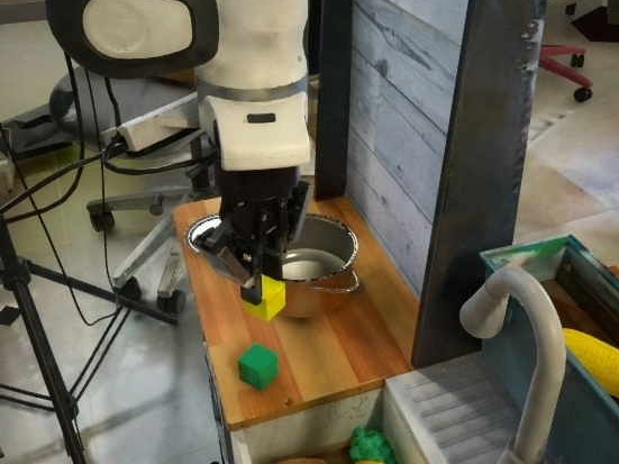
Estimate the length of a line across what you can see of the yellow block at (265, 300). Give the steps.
Real size ~ 3.8 cm
Opposite edges: (257, 316), (275, 281)
Size in pixels = sqrt((275 - 257)**2 + (316 - 281)**2) = 39 px
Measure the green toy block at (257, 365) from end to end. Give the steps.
Real size ~ 4.4 cm
Opposite edges: (242, 381), (272, 351)
Size in pixels = sqrt((272 - 242)**2 + (381 - 351)**2) = 42 px
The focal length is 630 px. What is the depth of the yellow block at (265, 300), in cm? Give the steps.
Depth = focal length * real size / size in pixels = 630 * 3.8 / 39 = 61.4 cm
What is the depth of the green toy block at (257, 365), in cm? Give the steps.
Depth = focal length * real size / size in pixels = 630 * 4.4 / 42 = 66.0 cm
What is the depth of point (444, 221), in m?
0.573
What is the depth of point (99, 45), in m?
0.417
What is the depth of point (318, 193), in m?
0.927
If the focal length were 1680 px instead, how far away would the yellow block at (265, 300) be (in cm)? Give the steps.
Depth = focal length * real size / size in pixels = 1680 * 3.8 / 39 = 163.7 cm
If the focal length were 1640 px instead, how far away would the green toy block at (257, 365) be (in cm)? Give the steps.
Depth = focal length * real size / size in pixels = 1640 * 4.4 / 42 = 171.8 cm
